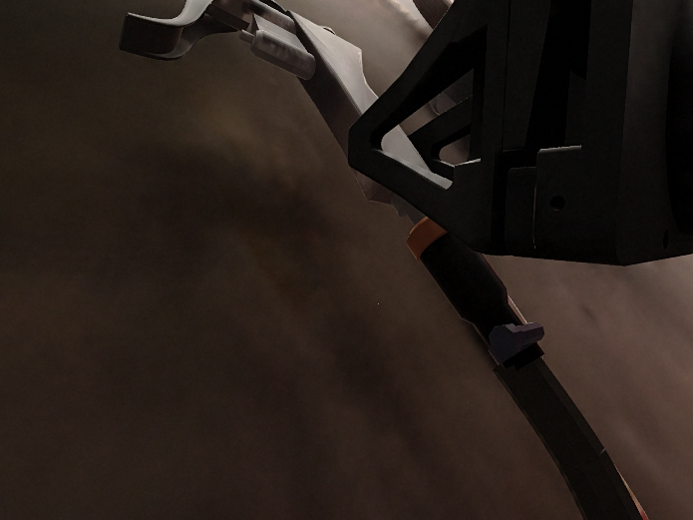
| depth reading for the black air hose at <618, 513> (meters) | 0.118 |
| the air blow gun at <271, 33> range from camera (meters) | 0.175 |
| range to the point at <463, 285> (meters) | 0.138 |
| Euclidean distance the point at <552, 445> to the black air hose at <618, 513> (meters) | 0.022 |
| 3D dist the air blow gun at <271, 33> to the point at <464, 113> (meters) | 0.084 |
| camera-to-point at <464, 113> distance (meters) | 0.158 |
| extra depth of the point at <563, 132> over the point at <563, 174> (meters) | 0.031 |
| depth reading for the point at <219, 1> (meters) | 0.171 |
